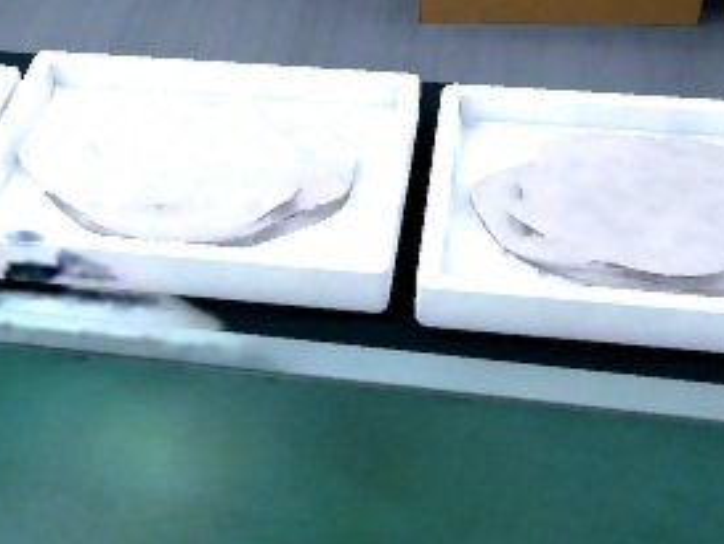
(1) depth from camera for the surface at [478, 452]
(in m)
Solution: That's 1.12 m.
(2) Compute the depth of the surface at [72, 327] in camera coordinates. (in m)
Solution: It's 1.21 m away.
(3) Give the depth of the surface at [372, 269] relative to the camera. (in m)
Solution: Somewhere near 1.20 m.
